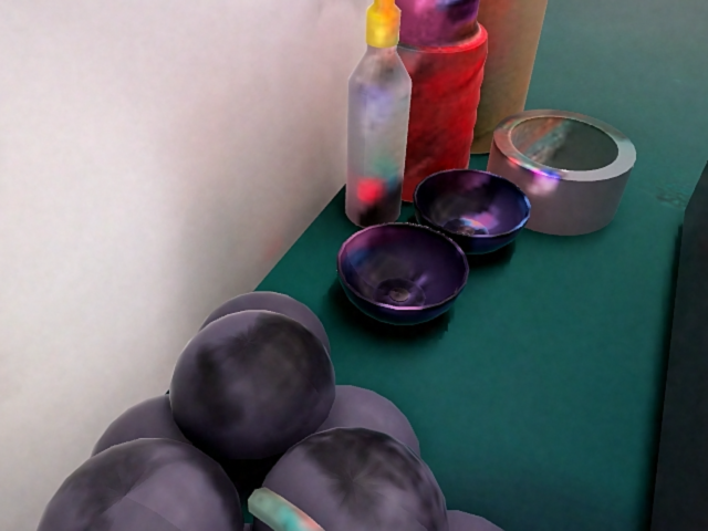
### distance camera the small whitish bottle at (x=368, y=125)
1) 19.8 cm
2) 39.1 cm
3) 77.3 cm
2)

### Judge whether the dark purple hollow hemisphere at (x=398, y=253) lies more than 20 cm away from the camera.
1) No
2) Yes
2)

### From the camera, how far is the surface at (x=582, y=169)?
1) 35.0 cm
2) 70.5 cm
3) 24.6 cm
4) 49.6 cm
4)

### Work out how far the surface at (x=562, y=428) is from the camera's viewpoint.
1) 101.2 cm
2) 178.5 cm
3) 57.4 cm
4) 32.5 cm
4)

